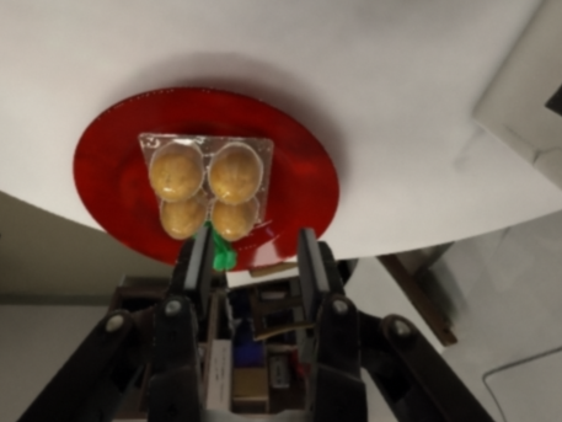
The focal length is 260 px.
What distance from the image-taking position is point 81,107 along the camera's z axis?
191 millimetres

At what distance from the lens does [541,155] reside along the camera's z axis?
0.615ft

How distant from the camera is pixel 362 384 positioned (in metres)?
0.078

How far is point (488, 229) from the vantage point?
1.228 ft

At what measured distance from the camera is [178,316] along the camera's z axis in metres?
0.088

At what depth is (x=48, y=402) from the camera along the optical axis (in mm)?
67

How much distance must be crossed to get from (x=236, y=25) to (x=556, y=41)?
199 millimetres

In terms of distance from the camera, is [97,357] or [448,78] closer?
[97,357]

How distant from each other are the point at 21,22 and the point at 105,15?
2.40 inches

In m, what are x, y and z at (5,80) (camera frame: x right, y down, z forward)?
(-0.223, -0.106, 0.167)

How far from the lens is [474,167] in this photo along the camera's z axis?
28.7 centimetres

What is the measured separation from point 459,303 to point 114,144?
805 millimetres

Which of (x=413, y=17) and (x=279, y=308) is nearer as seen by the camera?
(x=413, y=17)

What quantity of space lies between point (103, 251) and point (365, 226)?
1.875 metres

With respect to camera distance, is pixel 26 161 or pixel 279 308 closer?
pixel 26 161

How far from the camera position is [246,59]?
7.03 inches

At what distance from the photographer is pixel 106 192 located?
0.242 meters

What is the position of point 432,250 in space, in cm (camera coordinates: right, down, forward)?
(41.0, 9.4, 81.6)

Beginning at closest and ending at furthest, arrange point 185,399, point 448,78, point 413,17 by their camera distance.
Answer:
point 185,399
point 413,17
point 448,78

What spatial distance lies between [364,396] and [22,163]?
0.341 m

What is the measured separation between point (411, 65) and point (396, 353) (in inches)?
7.80

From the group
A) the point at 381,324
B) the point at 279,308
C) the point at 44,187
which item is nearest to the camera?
the point at 381,324

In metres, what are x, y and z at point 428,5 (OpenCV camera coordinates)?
(0.094, -0.137, 0.168)
